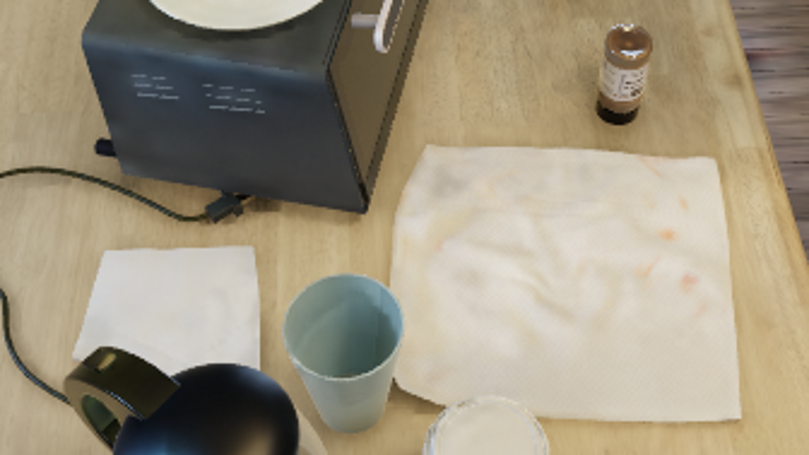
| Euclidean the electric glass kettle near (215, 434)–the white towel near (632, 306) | 43.5 cm |
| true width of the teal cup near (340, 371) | 8.4 cm |
